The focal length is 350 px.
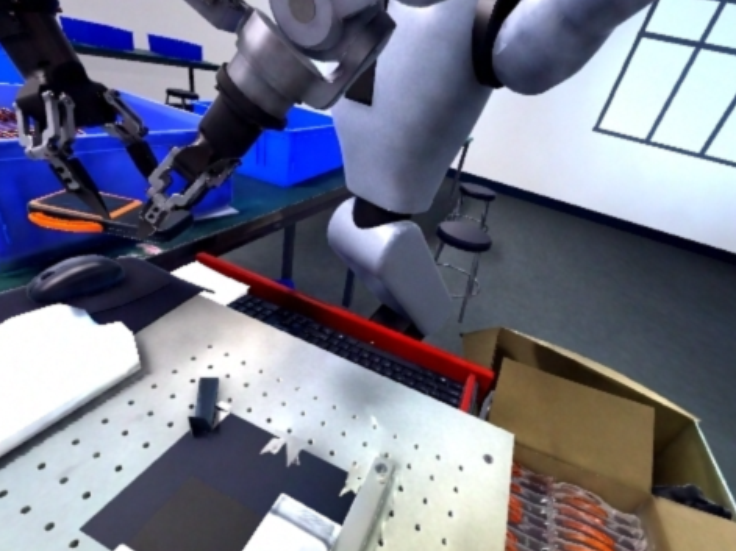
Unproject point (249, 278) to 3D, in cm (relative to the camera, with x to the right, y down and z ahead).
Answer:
(-22.0, 0.7, 68.1)

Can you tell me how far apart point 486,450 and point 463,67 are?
491mm

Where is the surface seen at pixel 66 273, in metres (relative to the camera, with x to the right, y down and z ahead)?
(-0.374, -0.001, 0.468)

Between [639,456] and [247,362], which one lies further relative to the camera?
[639,456]

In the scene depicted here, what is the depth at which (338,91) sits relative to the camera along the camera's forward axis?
0.331 m

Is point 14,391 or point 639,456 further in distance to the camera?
point 639,456

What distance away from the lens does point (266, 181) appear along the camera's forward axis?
1155 mm

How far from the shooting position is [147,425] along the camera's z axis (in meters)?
0.345

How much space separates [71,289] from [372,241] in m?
0.446

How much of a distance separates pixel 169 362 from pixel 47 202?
0.701ft

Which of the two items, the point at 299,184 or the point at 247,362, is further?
the point at 299,184

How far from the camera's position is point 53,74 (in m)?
0.342

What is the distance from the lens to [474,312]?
209.6cm

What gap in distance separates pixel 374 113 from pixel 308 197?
582 millimetres

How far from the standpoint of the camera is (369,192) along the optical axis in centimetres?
66.5

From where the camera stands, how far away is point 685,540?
1.663 ft

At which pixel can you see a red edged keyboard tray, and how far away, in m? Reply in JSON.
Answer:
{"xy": [475, 381], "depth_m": 0.557}

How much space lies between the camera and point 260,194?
3.439 ft
